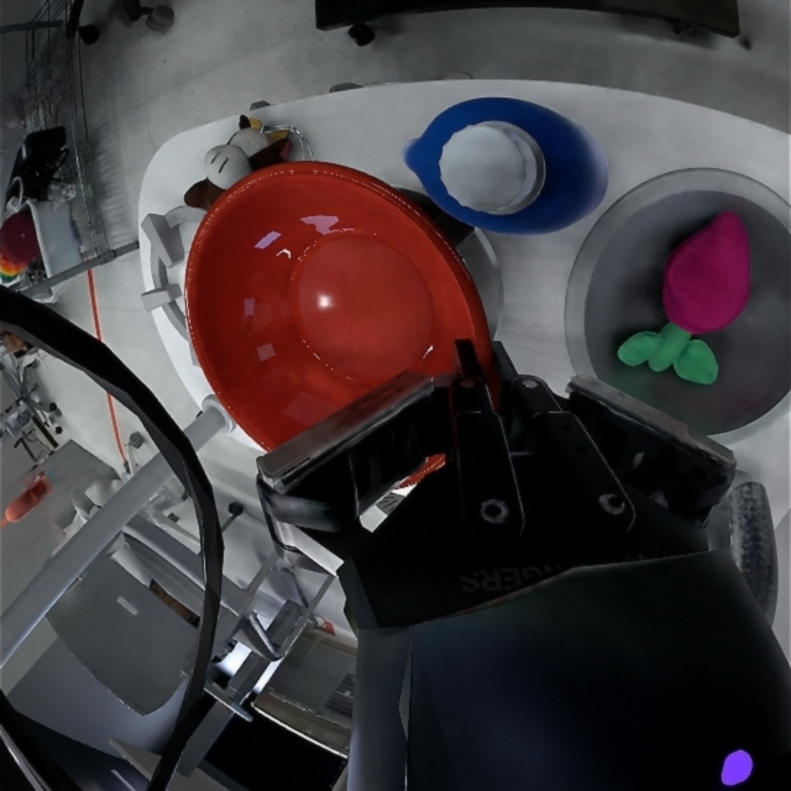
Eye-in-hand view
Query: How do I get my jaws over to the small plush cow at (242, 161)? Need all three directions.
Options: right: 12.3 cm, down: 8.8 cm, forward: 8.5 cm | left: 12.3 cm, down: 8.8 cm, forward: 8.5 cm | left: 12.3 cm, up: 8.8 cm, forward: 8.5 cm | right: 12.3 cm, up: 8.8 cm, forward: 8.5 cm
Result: left: 12.3 cm, up: 8.8 cm, forward: 8.5 cm
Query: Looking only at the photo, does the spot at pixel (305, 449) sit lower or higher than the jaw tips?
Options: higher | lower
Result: lower
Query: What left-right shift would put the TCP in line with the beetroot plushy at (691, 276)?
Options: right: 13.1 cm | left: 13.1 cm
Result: right: 13.1 cm
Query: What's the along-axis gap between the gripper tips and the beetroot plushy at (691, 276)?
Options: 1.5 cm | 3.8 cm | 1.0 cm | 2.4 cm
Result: 3.8 cm
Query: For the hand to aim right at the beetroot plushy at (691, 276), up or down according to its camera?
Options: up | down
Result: up
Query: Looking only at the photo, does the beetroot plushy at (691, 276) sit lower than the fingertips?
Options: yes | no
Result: no
